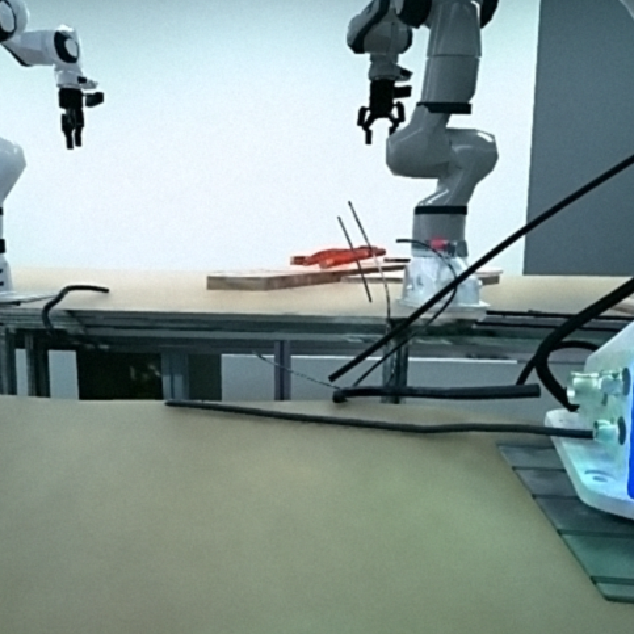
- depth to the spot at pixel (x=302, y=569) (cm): 25.3
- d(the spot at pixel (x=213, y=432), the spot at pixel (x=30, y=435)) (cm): 14.0
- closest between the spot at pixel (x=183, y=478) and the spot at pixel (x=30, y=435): spot at pixel (x=183, y=478)
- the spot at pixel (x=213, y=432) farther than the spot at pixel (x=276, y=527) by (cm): 13.4
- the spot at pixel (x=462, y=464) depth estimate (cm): 37.7
